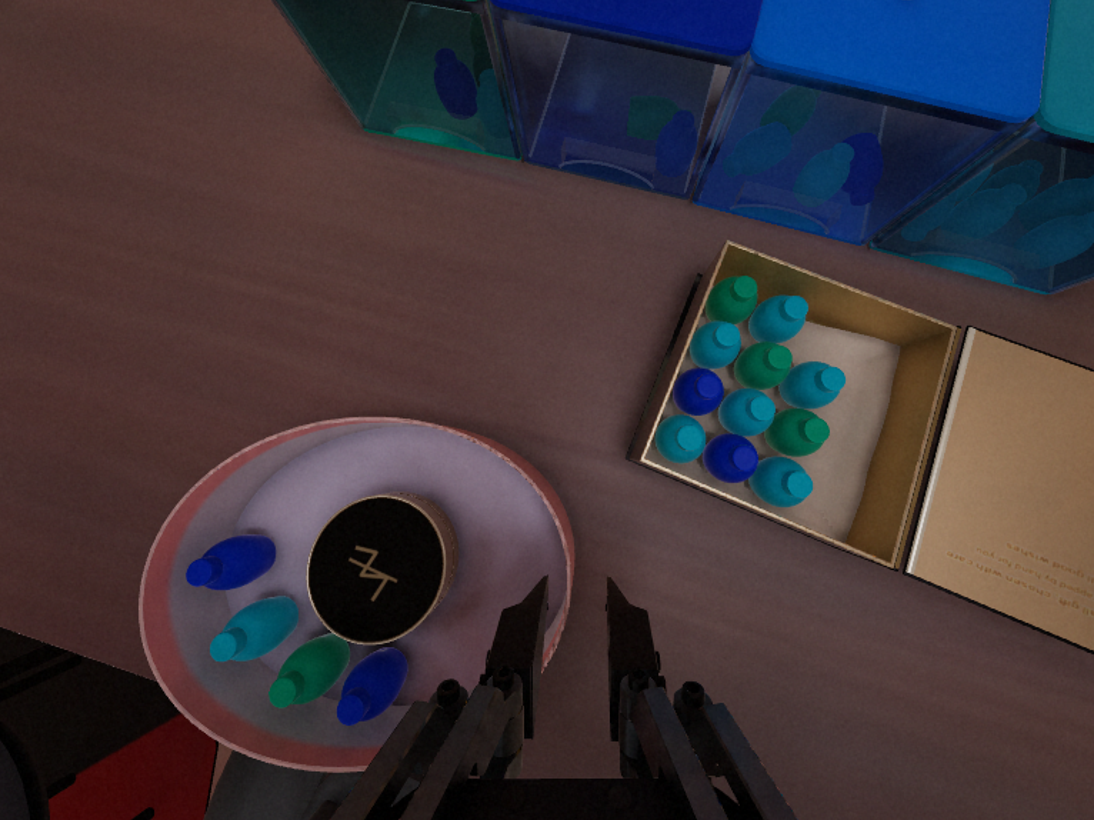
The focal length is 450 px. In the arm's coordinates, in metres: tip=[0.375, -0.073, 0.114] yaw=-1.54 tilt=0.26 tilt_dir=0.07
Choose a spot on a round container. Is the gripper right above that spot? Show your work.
Round container: at (366, 576)
Spot straight below the gripper: (580, 540)
Offset right in the image ≈ -0.111 m
Offset up in the image ≈ -0.013 m
Image right, in the arm's axes = (cos(yaw), sin(yaw)) = (cos(-1.54), sin(-1.54)) = (0.031, -1.000)
Image up, in the arm's axes = (-sin(yaw), cos(yaw)) = (1.000, 0.031)
Move = offset right * image right + offset up * image up = -0.111 * (0.031, -1.000) + (-0.013) * (1.000, 0.031) = (-0.016, 0.111) m
New position = tip + move = (0.375, -0.073) + (-0.016, 0.111) = (0.359, 0.038) m
Length of the move = sqrt((-0.016)^2 + 0.111^2) = 0.112 m
Lined up (within 0.02 m)? 0.112 >= 0.02, so no
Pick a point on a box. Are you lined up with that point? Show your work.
Box: at (1051, 497)
Spot straight below the gripper: (580, 540)
Offset right in the image ≈ 0.224 m
Offset up in the image ≈ 0.028 m
Image right, in the arm's axes = (cos(yaw), sin(yaw)) = (cos(-1.54), sin(-1.54)) = (0.031, -1.000)
Image up, in the arm's axes = (-sin(yaw), cos(yaw)) = (1.000, 0.031)
Move = offset right * image right + offset up * image up = 0.224 * (0.031, -1.000) + 0.028 * (1.000, 0.031) = (0.035, -0.223) m
New position = tip + move = (0.375, -0.073) + (0.035, -0.223) = (0.410, -0.296) m
Length of the move = sqrt(0.035^2 + (-0.223)^2) = 0.226 m
Lined up (within 0.02 m)? 0.226 >= 0.02, so no
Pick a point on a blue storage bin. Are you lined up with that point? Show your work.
Blue storage bin: at (866, 49)
Spot straight below the gripper: (580, 540)
Offset right in the image ≈ 0.125 m
Offset up in the image ≈ 0.218 m
Image right, in the arm's axes = (cos(yaw), sin(yaw)) = (cos(-1.54), sin(-1.54)) = (0.031, -1.000)
Image up, in the arm's axes = (-sin(yaw), cos(yaw)) = (1.000, 0.031)
Move = offset right * image right + offset up * image up = 0.125 * (0.031, -1.000) + 0.218 * (1.000, 0.031) = (0.222, -0.118) m
New position = tip + move = (0.375, -0.073) + (0.222, -0.118) = (0.597, -0.191) m
Length of the move = sqrt(0.222^2 + (-0.118)^2) = 0.251 m
Lined up (within 0.02 m)? 0.251 >= 0.02, so no
